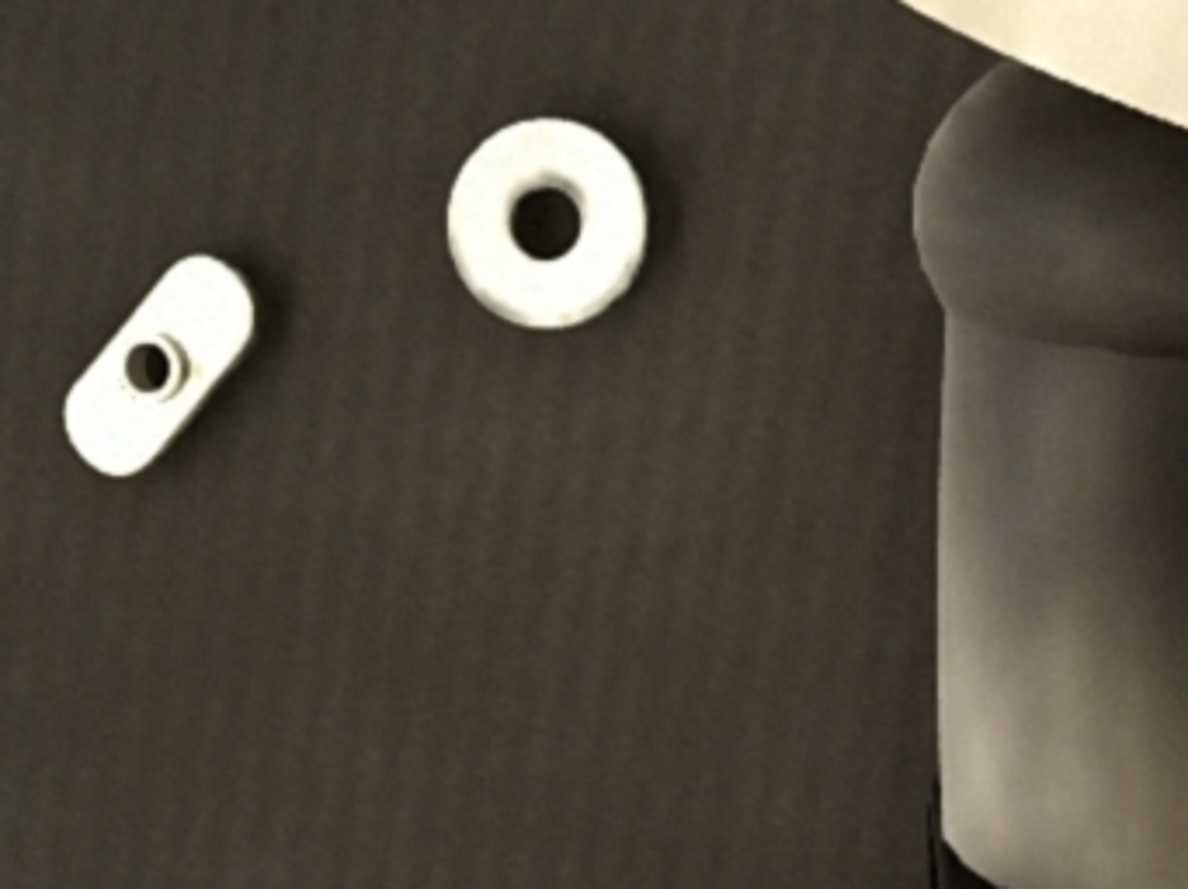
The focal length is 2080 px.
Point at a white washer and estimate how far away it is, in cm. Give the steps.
Position in the image: (547, 307)
Opposite edges: (548, 118), (548, 329)
Size in the image = 329 - 118 = 211 px
Physical size ≈ 1.9 cm
Depth = focal length * physical size / size in the image = 2080 * 1.9 / 211 = 18.7 cm
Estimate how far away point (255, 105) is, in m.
0.201
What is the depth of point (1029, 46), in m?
0.094
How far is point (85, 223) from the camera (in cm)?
20.5
